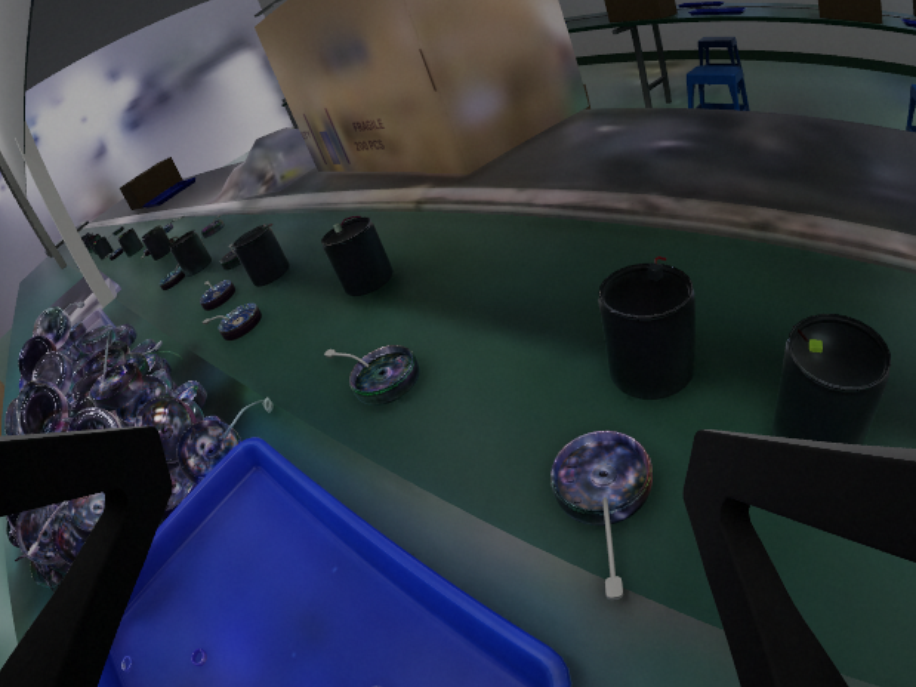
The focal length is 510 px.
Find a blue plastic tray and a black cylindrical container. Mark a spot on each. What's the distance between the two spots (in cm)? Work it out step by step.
Blue plastic tray: pixel (349, 625), depth ≈ 28.0 cm
Black cylindrical container: pixel (657, 347), depth ≈ 31.2 cm
Gap across the image ≈ 26.1 cm
Depth gap = 31.2 − 28.0 = 3.2 cm
Distance = √(gap across the image² + depth gap²) = √(26.1² + 3.2²) = 26.3 cm
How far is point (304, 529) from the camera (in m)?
0.347
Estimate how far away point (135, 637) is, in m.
0.313
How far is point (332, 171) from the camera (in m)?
1.162
